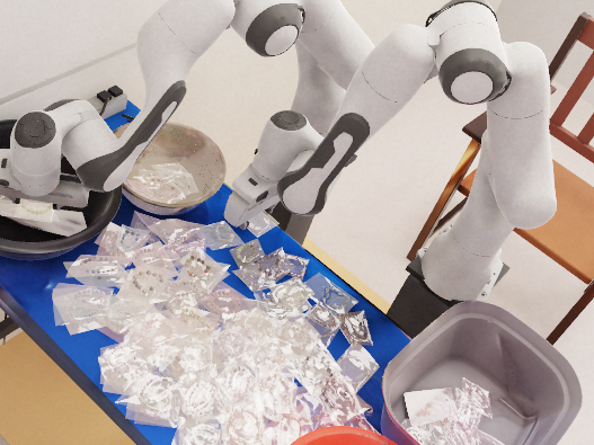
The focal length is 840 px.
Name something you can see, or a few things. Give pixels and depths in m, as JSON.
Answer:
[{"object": "flat whitish rectangle", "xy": [420, 405], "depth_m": 1.646}, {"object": "heaped bagged bracelet", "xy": [121, 304], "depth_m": 1.577}, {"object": "gray plastic bin", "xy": [431, 361], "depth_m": 1.705}, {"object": "armchair", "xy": [586, 212], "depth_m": 2.889}]

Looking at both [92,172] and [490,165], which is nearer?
[92,172]

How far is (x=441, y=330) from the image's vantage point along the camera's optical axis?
165.9cm

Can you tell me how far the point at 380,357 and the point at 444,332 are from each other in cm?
14.2

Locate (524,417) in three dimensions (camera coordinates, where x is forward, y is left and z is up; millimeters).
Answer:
(1710, -458, -393)

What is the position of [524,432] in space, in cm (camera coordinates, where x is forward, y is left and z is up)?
(167.7, -44.9, -41.4)

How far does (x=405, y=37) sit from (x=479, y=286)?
25.49 inches

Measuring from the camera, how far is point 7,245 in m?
1.53

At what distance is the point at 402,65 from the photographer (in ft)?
4.76

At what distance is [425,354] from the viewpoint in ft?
5.43

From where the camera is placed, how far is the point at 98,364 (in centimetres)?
152.9

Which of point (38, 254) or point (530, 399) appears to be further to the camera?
point (530, 399)

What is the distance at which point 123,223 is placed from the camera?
177.7cm

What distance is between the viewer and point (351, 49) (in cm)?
171.3

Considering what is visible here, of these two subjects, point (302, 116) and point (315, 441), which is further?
point (302, 116)

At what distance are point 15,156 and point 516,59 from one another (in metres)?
0.88

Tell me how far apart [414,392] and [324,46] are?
2.321 ft

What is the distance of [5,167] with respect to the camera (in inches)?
60.56
